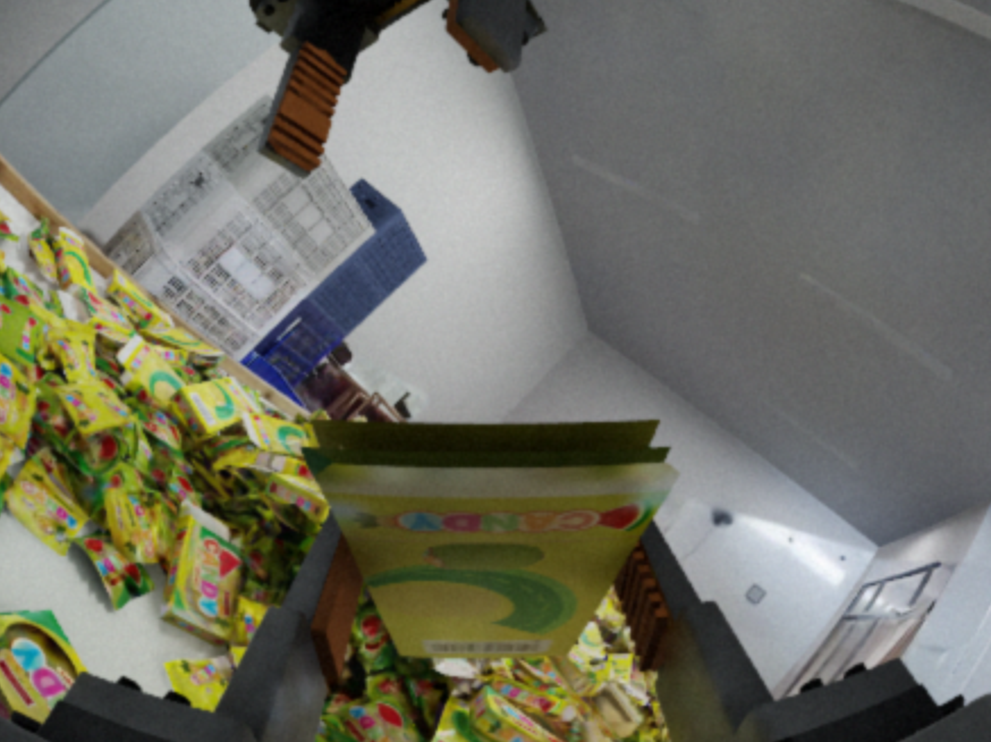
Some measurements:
**Question:** remaining end effector advance to the green sachet at x=119, y=582 in millimetres?
**Answer:** Approximately 121 millimetres

**Question:** How close are the fingertips to the green candy packet at x=3, y=318, distance-wise in millimetres?
**Answer:** Approximately 410 millimetres

**Question:** Find the gripper displacement, left-right and up-down in the camera view, that aligns it with the green sachet at x=119, y=582. Give it in millimetres.
**Answer:** Left 248 millimetres, then down 173 millimetres

